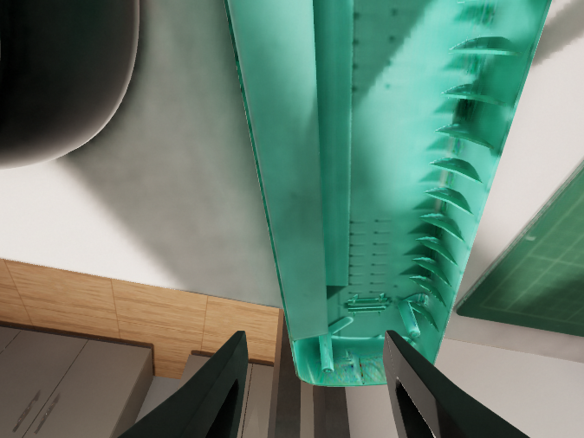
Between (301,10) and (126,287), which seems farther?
(126,287)

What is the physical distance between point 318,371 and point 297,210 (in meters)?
0.155

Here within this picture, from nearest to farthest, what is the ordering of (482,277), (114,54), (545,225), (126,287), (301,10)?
(301,10), (114,54), (545,225), (482,277), (126,287)

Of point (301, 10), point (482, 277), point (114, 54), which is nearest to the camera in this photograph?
point (301, 10)

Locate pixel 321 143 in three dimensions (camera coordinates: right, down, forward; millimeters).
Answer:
(14, -36, 134)

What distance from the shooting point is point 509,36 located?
0.312ft

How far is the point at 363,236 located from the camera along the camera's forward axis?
0.543 ft

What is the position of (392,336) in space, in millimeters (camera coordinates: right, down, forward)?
(34, 39, 93)

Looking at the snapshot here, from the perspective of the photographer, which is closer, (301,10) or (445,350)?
(301,10)

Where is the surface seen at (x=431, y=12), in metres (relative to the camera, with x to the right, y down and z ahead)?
(0.052, -0.077, 0.102)

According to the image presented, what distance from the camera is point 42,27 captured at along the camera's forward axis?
0.282 feet

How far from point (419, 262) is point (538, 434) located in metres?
1.123

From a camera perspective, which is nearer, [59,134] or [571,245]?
[59,134]

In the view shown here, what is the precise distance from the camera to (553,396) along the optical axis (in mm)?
816

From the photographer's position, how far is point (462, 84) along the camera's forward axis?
0.376 ft

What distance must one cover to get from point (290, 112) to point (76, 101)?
0.262ft

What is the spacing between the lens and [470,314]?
0.667ft

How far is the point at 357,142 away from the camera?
0.435 ft

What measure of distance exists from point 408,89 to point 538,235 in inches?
4.79

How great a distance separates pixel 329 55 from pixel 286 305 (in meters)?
0.124

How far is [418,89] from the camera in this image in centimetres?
11.8

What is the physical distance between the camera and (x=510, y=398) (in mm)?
939

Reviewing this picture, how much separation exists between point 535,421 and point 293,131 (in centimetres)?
123.8
